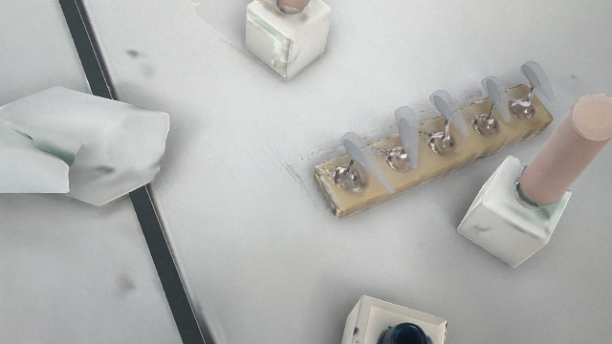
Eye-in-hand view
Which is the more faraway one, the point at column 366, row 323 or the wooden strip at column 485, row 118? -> The wooden strip at column 485, row 118
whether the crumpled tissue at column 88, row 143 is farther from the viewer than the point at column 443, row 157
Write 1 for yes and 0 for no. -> 0
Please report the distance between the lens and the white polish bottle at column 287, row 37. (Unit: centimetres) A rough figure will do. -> 24 centimetres
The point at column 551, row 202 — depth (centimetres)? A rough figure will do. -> 20 centimetres
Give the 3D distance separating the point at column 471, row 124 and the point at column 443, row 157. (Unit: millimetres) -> 23 millimetres
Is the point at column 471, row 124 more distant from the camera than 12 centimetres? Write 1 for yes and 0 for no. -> 1
